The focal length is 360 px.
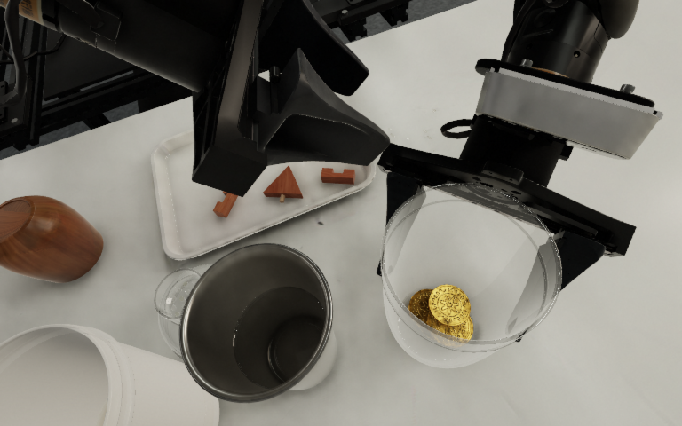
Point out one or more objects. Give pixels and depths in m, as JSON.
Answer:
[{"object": "clear cup", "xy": [478, 252], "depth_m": 0.252}, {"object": "silver metal cup", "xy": [278, 302], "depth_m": 0.266}, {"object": "brown wooden cup", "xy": [34, 235], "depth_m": 0.318}, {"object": "wooden triangle", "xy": [288, 180], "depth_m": 0.390}, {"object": "notched wooden stick", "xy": [223, 210], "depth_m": 0.377}]

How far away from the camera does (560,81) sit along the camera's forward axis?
0.537ft

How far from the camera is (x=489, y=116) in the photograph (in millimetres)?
176

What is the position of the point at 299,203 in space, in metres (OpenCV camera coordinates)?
(-0.045, -0.010, 0.384)

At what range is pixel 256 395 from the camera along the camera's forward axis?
0.182 m

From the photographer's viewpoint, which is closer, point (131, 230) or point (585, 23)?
point (585, 23)

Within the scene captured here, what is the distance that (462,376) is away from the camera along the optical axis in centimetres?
28.6

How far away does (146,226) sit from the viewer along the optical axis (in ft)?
1.304

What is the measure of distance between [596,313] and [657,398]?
0.066 metres

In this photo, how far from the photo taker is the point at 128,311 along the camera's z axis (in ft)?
1.146

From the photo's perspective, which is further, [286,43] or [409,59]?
[409,59]

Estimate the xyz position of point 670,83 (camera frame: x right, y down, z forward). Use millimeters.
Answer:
(378, -148, 408)

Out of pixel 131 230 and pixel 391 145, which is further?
pixel 131 230

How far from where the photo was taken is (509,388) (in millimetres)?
278

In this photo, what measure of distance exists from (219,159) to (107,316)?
1.060ft

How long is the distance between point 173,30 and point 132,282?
1.014 feet

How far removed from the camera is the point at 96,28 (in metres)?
0.125

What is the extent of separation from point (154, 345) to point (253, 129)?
0.924ft
